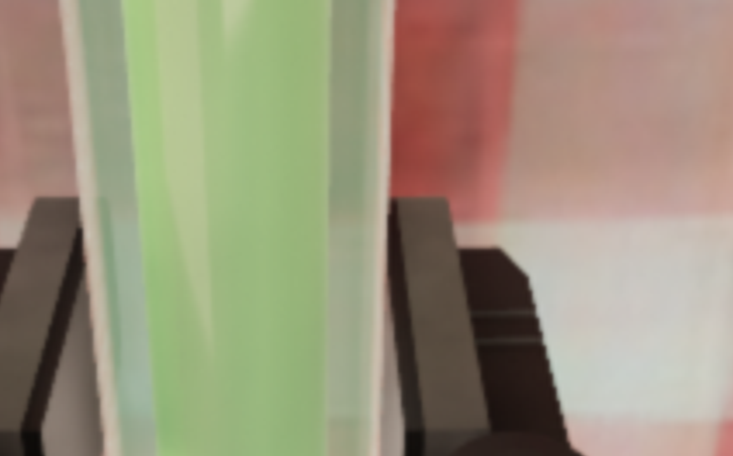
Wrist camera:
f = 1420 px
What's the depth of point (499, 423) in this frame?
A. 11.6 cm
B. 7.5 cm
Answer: A.
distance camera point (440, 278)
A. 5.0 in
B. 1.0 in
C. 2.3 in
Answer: A.
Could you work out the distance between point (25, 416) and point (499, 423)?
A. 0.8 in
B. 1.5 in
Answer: B.
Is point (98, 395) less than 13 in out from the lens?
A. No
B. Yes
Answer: B.
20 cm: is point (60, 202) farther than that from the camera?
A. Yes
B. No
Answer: B.
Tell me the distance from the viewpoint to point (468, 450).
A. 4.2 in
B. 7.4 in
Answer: A.
